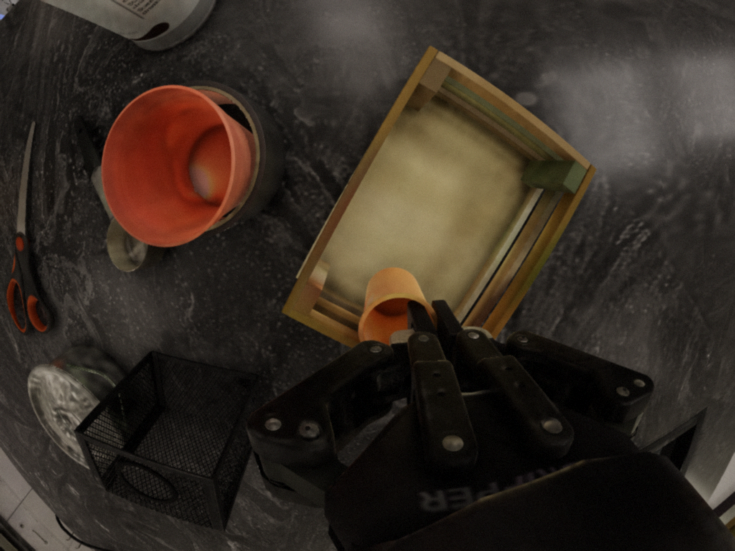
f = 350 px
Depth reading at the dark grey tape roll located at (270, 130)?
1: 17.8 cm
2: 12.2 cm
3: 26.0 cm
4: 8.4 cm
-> 1
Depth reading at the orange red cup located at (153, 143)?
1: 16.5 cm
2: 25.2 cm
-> 1
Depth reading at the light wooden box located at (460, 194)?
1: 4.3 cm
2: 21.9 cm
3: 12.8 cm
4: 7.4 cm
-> 2
